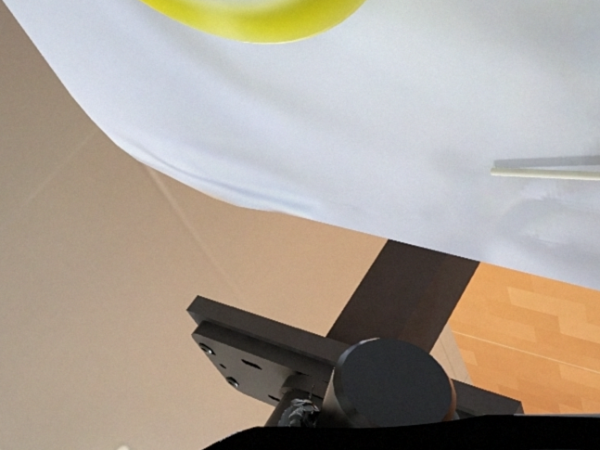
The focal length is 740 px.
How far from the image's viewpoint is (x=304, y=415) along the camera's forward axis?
0.352 ft

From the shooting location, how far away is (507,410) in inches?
12.89

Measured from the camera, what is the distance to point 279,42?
0.613 ft

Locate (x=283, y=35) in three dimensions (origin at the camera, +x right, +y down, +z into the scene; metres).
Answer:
(-0.004, -0.046, 0.184)

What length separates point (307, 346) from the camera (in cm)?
39.5

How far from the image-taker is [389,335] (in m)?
0.41

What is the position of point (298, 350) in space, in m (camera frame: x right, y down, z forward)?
(-0.001, 0.068, 0.398)

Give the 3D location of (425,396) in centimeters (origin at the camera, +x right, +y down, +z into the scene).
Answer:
(1.7, 2.4, 10.1)

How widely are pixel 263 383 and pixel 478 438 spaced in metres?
0.44

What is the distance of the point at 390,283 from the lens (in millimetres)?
430

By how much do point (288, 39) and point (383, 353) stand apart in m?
0.10

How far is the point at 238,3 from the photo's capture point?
18.4 cm

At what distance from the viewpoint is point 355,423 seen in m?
0.10

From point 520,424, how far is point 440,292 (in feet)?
1.40

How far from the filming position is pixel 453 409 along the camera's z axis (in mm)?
101
